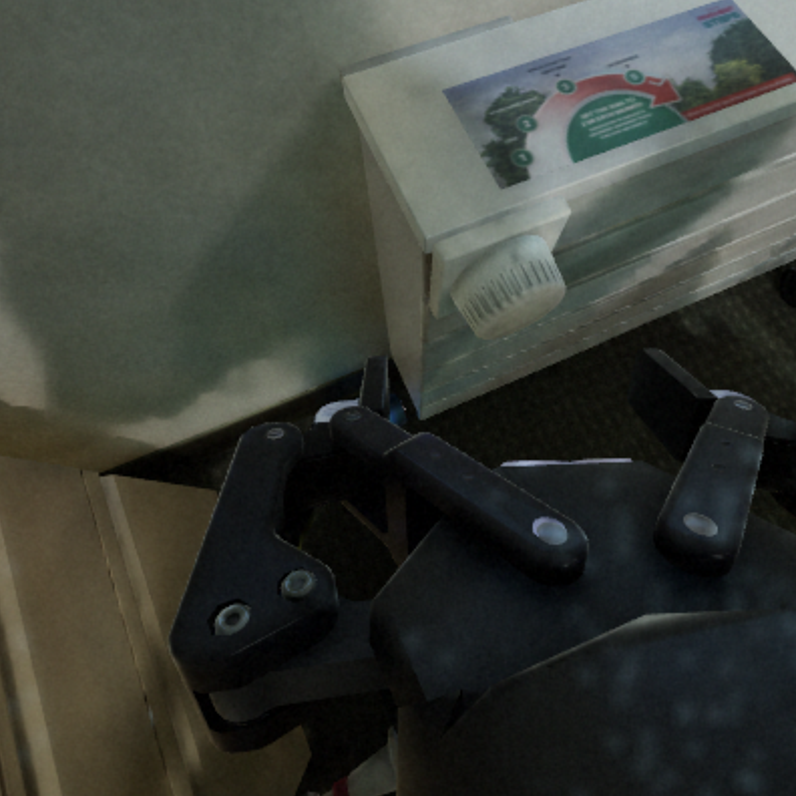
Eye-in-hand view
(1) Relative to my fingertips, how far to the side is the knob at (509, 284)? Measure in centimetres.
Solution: 1.8 centimetres to the right
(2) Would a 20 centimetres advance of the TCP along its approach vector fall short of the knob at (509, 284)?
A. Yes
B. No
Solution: B
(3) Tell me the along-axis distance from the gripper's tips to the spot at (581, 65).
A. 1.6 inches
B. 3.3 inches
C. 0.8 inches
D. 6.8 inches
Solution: D
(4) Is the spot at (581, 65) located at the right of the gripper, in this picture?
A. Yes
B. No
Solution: A
